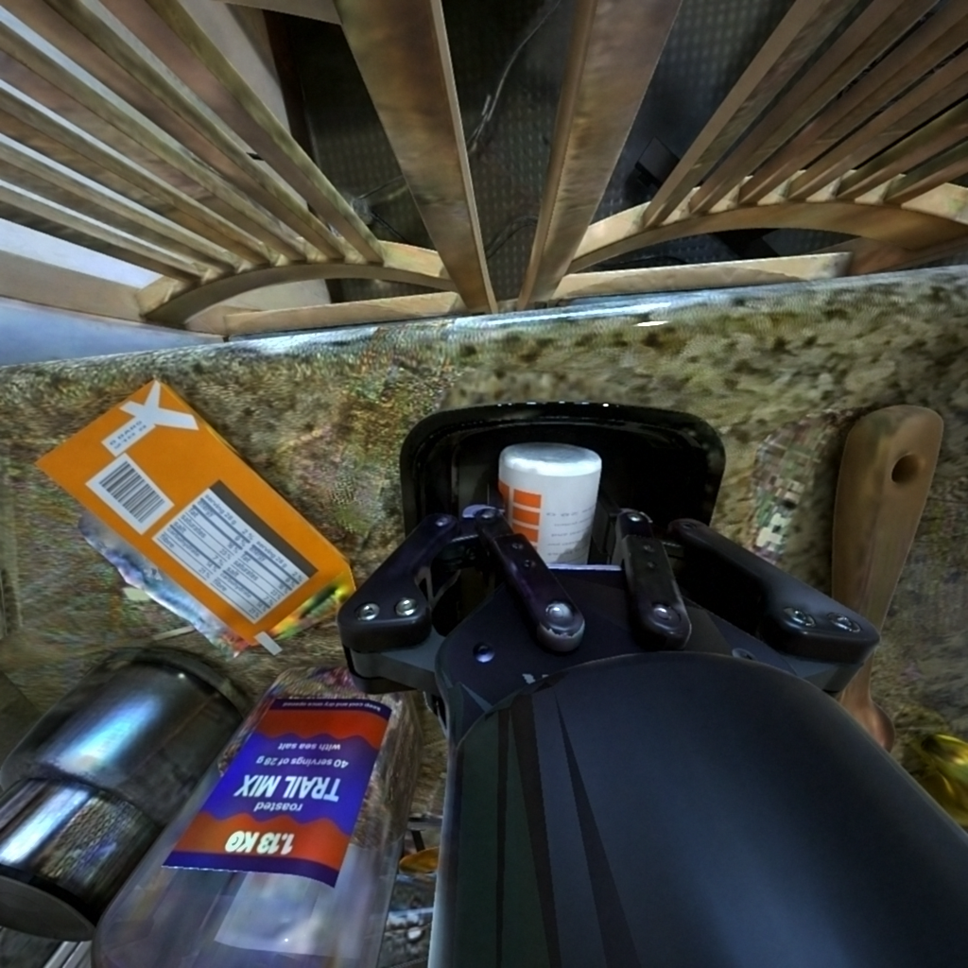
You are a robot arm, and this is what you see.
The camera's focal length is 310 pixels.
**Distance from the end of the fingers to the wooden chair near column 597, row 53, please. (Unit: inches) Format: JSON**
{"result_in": 7}

